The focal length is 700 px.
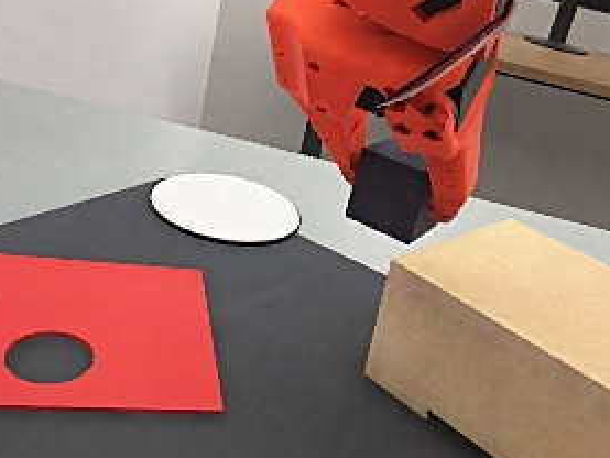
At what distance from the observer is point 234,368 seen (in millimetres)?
342

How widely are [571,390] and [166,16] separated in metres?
1.79

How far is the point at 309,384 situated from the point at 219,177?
0.24 m

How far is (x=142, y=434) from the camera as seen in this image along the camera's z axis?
0.955ft

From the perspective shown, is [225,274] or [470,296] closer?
[470,296]

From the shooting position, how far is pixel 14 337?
322mm

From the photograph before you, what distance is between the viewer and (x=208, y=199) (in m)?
0.50

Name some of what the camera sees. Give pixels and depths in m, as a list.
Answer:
- red flat plate [78, 300]: 0.358 m
- wooden box [571, 366]: 0.278 m

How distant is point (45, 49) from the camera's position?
1.25 meters

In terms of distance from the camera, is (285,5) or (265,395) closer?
(285,5)

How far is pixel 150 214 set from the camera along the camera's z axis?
18.50 inches

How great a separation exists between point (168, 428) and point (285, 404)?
0.06 metres

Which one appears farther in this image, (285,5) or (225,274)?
(225,274)

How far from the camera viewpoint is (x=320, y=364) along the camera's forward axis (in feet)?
1.18

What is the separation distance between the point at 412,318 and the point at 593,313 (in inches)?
3.20

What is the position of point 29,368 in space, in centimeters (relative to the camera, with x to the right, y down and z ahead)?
(-12.0, 6.1, 31.1)

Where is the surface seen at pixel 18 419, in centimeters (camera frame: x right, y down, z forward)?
(-11.3, 7.5, 28.4)

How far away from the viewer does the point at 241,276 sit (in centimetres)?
42.3
